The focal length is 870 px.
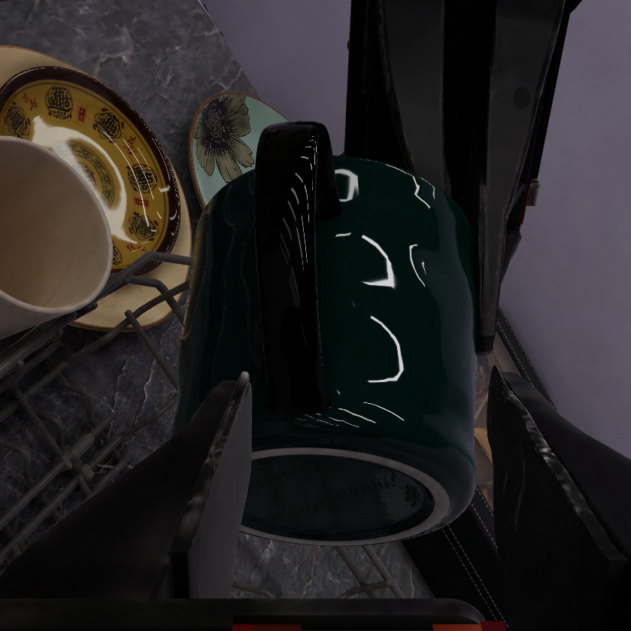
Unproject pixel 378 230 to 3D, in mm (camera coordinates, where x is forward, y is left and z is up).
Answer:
(232, -17, 23)

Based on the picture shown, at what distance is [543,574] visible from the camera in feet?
0.452

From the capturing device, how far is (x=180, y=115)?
2.375 feet

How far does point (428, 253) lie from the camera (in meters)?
0.238

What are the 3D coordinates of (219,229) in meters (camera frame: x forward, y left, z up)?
(0.250, 0.028, 0.025)

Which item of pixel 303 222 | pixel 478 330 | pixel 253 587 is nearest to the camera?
pixel 303 222

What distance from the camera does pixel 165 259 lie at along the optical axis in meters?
0.502

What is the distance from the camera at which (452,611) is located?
0.098 m

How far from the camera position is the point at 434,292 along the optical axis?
0.758 feet

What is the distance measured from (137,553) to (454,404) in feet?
0.414

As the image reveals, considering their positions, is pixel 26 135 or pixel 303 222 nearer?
pixel 303 222

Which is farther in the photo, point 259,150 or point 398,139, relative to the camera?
point 398,139

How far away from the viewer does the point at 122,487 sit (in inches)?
5.05

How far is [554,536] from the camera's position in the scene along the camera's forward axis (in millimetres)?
132

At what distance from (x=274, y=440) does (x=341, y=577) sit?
50.3 cm

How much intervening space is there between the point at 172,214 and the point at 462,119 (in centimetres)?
35.9

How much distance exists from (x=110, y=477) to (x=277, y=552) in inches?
6.36
